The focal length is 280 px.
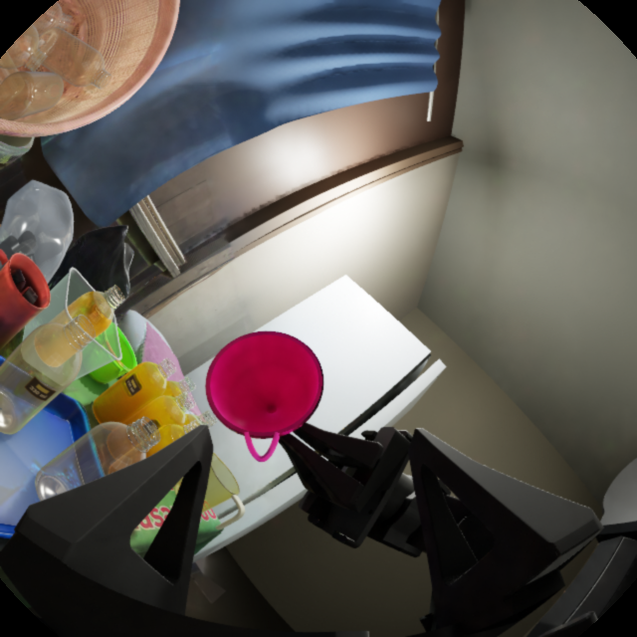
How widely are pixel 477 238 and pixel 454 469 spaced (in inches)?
67.18

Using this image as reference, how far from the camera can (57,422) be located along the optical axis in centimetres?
23.8

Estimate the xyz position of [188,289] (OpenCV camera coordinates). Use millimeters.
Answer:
(-401, -91, 810)

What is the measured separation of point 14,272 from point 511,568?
41.3 cm

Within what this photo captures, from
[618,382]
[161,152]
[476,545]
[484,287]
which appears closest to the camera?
[476,545]

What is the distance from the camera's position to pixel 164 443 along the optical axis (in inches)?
11.65

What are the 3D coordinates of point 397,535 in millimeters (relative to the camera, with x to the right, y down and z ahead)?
(63, 173, 173)

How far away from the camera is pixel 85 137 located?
312 millimetres

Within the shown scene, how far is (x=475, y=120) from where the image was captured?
97.8cm

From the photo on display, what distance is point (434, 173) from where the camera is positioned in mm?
1179

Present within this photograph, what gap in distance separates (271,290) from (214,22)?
0.891 m

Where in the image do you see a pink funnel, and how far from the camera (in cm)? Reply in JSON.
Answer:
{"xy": [271, 404], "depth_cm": 18.3}

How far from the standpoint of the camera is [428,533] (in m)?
0.076

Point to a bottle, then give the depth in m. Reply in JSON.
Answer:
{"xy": [54, 351], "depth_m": 0.160}

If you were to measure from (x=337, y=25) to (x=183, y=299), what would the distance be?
2.899 ft

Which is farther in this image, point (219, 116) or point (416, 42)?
point (416, 42)

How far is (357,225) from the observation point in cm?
111.6

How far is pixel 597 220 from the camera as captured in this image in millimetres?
732

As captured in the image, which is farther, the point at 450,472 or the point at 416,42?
the point at 416,42
